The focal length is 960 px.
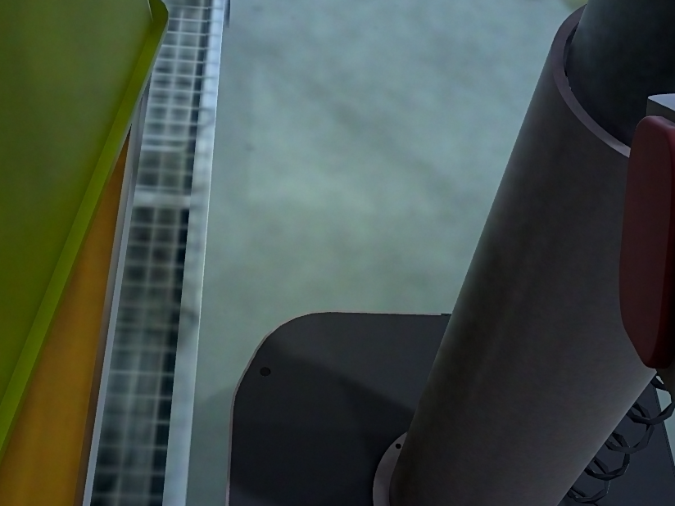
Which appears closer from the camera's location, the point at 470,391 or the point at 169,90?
the point at 470,391

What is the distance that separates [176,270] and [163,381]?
0.176 metres

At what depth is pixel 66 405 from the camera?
317mm

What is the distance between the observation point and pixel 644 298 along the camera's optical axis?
0.416ft

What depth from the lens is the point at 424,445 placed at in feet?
2.772

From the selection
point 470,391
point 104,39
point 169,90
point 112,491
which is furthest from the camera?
point 169,90

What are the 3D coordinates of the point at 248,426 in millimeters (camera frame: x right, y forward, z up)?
(-97, 1040, -190)

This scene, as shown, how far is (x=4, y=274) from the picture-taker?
0.973ft

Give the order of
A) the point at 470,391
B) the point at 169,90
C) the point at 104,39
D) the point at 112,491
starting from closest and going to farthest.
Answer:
the point at 104,39 < the point at 470,391 < the point at 112,491 < the point at 169,90

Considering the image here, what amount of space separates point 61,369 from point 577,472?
22.68 inches

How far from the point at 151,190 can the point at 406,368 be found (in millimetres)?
508

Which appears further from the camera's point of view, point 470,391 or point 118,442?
point 118,442

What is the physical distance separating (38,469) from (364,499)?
0.737 meters

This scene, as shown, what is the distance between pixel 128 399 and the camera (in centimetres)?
118.6

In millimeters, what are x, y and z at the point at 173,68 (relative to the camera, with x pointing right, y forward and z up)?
(-267, 1561, 299)

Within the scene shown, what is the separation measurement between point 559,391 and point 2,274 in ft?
1.517

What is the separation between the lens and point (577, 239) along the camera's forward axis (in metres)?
0.560

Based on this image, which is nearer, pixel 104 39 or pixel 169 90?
pixel 104 39

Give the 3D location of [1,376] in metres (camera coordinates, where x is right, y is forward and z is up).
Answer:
(-0.108, 0.303, -0.039)

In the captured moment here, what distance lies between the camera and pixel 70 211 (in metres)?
0.349

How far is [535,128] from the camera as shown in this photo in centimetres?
56.3

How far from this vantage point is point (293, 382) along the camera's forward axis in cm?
108.0

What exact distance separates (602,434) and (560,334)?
157mm
